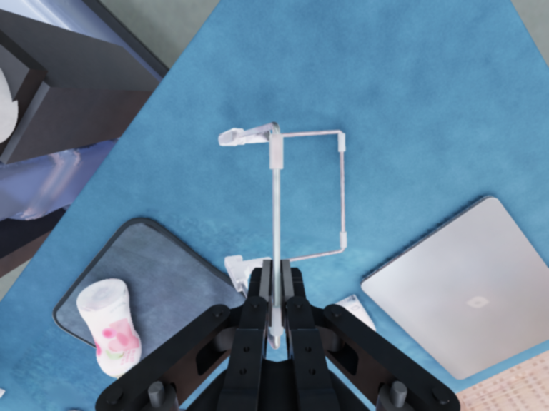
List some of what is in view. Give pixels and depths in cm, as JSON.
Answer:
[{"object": "laptop", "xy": [485, 304], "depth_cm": 39.8}]

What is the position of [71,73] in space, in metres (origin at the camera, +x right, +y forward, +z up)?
(-0.294, 0.375, 0.192)

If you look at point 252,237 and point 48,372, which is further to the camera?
point 48,372

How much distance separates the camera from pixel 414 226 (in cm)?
36.8

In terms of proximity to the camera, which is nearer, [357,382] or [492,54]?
[357,382]

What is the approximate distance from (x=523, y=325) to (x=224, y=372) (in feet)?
1.752

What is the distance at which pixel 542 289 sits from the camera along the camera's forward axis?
38.3 centimetres

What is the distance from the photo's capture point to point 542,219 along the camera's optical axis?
1.165ft

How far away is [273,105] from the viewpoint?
0.314 meters

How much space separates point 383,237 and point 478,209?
0.123 m

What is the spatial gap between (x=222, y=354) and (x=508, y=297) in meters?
0.467

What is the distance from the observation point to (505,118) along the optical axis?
0.308m

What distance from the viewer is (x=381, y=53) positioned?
0.946ft

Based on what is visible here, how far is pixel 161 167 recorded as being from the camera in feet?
1.152

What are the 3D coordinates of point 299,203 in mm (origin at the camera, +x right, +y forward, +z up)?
(35, 362, 2)

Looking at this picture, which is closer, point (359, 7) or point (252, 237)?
point (359, 7)

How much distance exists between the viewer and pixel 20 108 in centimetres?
32.1

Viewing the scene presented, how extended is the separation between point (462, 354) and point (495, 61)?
448mm
